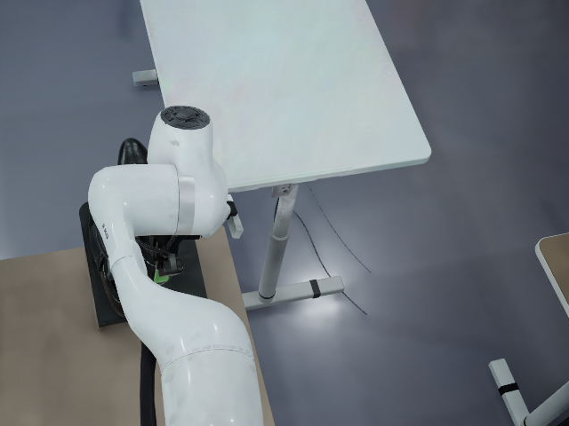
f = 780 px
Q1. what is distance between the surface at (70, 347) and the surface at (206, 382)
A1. 0.75 m

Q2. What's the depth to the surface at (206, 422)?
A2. 0.83 m

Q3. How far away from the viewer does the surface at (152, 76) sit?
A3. 3.04 m

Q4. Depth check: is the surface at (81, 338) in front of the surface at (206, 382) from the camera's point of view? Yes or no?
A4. no

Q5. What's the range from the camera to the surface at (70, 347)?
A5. 1.52 m

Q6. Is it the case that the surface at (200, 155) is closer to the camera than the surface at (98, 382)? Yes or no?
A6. yes

